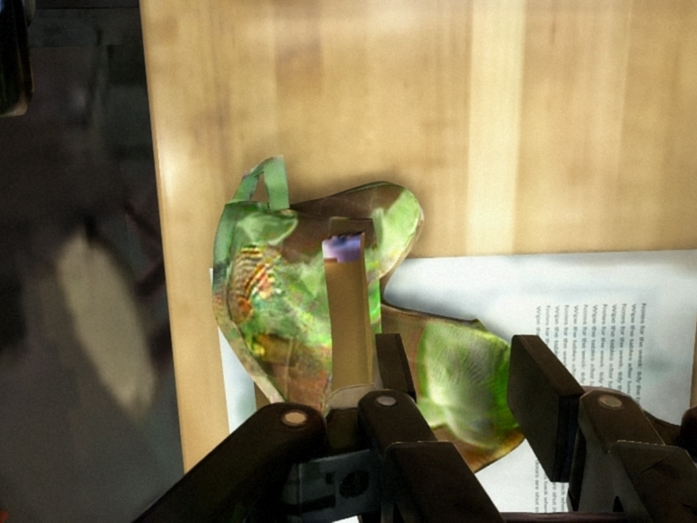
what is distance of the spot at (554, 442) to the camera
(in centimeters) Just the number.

13.3

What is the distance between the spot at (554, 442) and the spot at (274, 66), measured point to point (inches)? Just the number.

10.2

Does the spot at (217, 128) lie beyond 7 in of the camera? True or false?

True.

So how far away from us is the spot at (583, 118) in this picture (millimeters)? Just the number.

316

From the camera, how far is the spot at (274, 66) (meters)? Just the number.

0.327

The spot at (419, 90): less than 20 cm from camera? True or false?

False.

